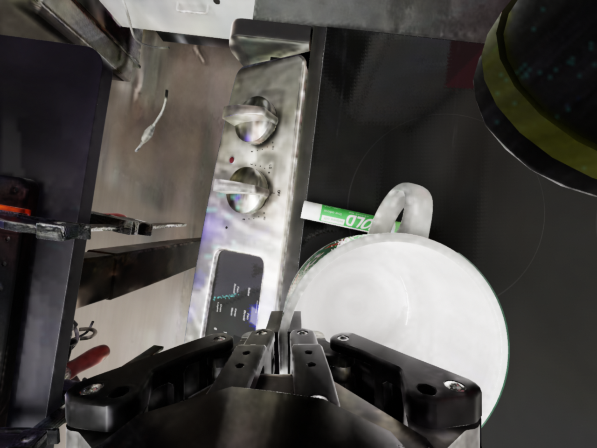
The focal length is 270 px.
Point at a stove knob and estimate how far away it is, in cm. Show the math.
Pixel: (254, 118)
Edge pixels: (244, 101), (258, 144)
Size in the image = √((258 − 244)² + (144 − 101)²) = 45 px
Real size ≈ 5.1 cm
Distance from the camera = focal length × real size / size in the image = 270 × 5.1 / 45 = 30.6 cm
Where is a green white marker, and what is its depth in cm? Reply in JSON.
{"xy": [329, 215], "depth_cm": 27.1}
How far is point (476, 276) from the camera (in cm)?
14.4
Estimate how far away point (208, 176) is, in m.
1.225
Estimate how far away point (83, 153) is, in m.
0.292
